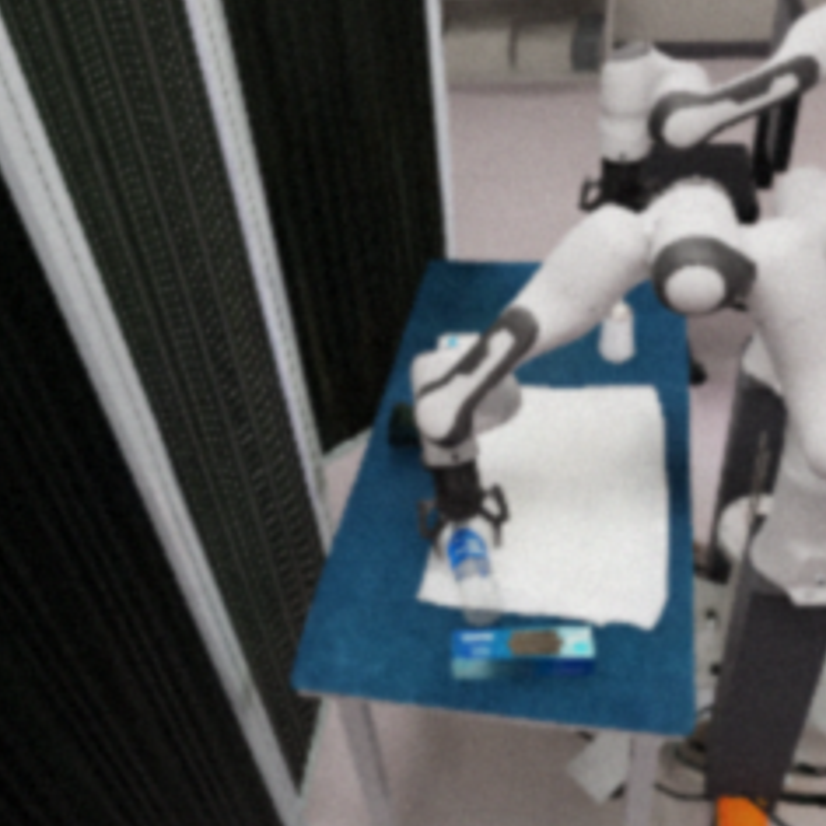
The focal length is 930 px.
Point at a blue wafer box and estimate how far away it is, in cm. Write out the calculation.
Position in the image: (498, 652)
Endpoints: (451, 655), (594, 649)
Span in the image = √((594 − 451)² + (655 − 649)²) = 143 px
Physical span ≈ 20.9 cm
Distance from the camera = focal length × physical span / span in the image = 930 × 20.9 / 143 = 135.9 cm
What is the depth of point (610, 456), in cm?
171.5
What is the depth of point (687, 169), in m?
2.876
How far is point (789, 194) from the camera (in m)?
1.647
